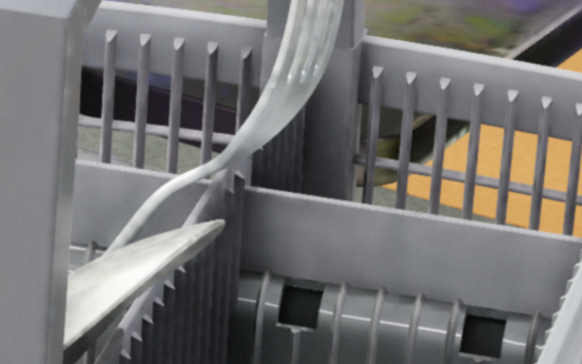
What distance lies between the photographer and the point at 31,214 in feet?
1.90

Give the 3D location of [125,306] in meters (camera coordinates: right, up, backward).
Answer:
(-0.028, -0.021, -0.669)

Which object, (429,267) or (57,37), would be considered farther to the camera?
(429,267)

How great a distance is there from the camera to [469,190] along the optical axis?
2.616 ft

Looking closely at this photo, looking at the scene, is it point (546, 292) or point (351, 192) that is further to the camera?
point (351, 192)

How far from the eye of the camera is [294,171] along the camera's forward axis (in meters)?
0.79

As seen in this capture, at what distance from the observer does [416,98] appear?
79.6 centimetres

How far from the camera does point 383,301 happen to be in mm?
745

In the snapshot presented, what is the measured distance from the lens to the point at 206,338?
730 mm

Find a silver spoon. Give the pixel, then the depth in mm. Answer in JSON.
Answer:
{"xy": [102, 291], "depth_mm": 627}

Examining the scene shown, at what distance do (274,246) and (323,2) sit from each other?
0.06m

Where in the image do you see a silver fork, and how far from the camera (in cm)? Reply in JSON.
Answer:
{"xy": [270, 110], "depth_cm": 70.8}

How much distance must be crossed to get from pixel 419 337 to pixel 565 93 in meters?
0.07

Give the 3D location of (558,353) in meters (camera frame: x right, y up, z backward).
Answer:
(0.046, -0.030, -0.672)

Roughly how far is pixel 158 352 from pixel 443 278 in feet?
0.25

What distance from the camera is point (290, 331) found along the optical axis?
74.9 cm

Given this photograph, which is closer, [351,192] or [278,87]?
[278,87]

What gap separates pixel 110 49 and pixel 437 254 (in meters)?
0.10

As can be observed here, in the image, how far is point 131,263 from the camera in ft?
2.06
